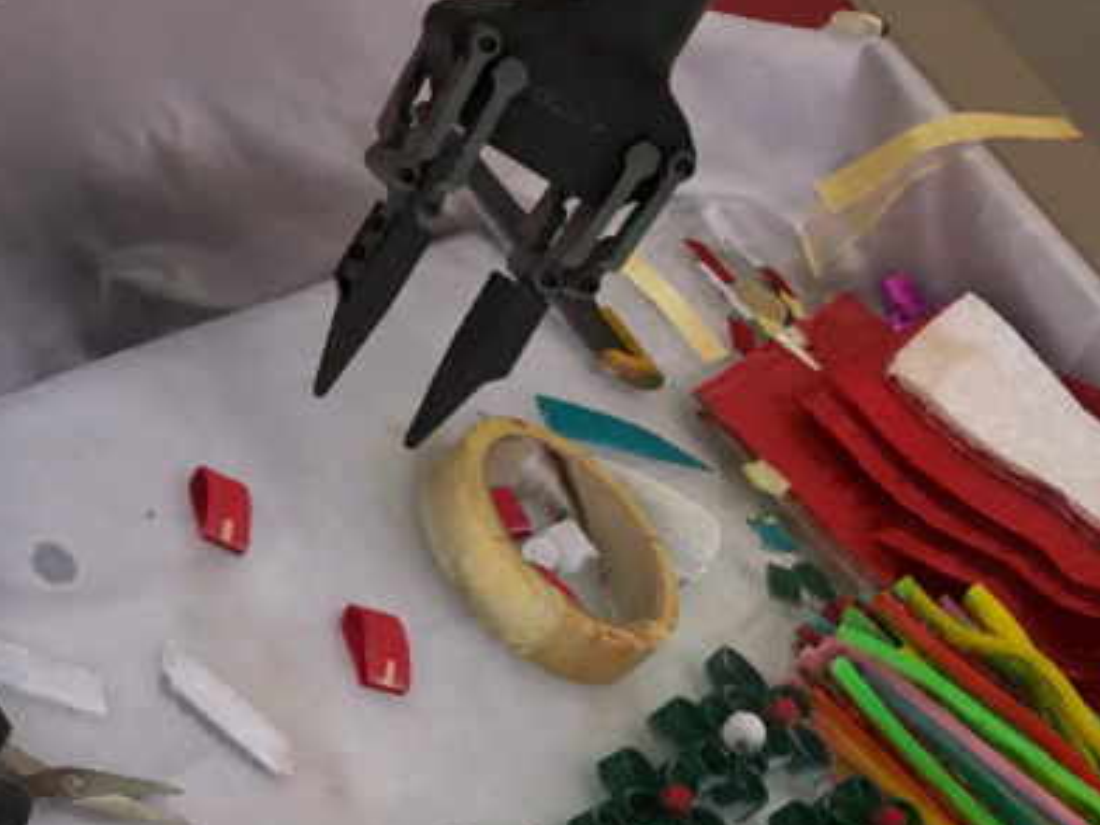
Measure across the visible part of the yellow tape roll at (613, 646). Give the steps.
True size: about 9.1 cm
Opposite edges: (453, 443), (645, 659)
Apparent size = sqrt((645 - 453)^2 + (659 - 443)^2) = 289 px
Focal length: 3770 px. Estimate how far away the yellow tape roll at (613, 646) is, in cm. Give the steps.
Depth = focal length * true size / apparent size = 3770 * 9.1 / 289 = 118.7 cm
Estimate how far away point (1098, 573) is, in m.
1.359
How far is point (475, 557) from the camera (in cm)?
117.2
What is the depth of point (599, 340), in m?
1.336
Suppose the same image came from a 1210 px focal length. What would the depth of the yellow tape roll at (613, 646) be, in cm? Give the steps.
Depth = focal length * true size / apparent size = 1210 * 9.1 / 289 = 38.1 cm
